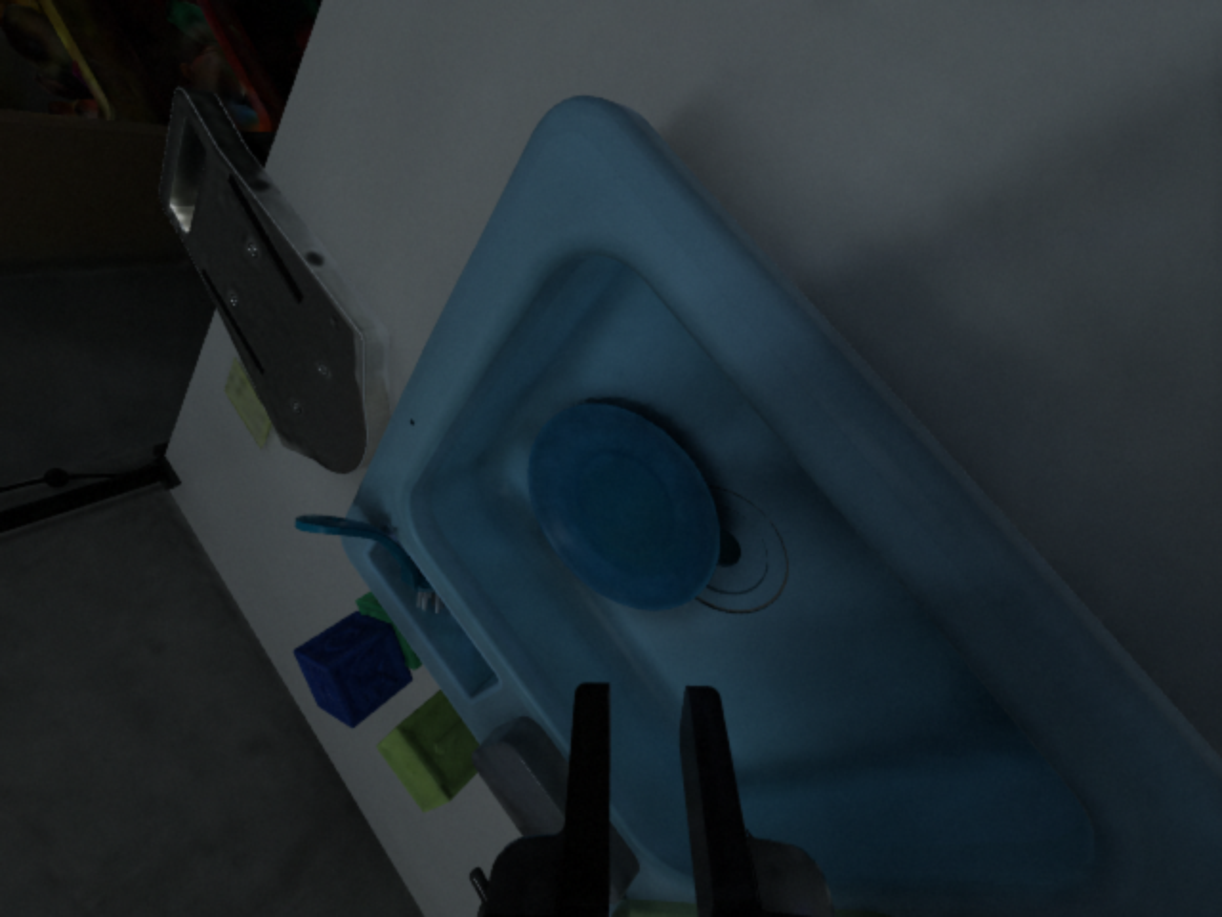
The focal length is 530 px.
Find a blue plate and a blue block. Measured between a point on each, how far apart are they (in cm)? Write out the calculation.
Blue plate: at (663, 524), depth ≈ 22.7 cm
Blue block: at (342, 652), depth ≈ 38.4 cm
Difference in the image plane ≈ 24.3 cm
Depth difference = 38.4 − 22.7 = 15.7 cm
Straight-line distance = √(difference in the image plane² + depth difference²) = √(24.3² + 15.7²) = 28.9 cm
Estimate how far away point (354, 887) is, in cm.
82.2
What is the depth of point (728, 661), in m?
0.239
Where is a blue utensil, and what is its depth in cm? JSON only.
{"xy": [417, 585], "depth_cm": 25.9}
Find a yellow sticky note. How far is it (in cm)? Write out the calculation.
Position in the image: (260, 423)
Edges: (229, 372), (266, 439)
Apparent size = √((266 − 229)² + (439 − 372)²) = 77 px
Real size ≈ 7.2 cm
Depth = focal length × real size / apparent size = 530 × 7.2 / 77 = 49.6 cm
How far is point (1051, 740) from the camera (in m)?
0.113
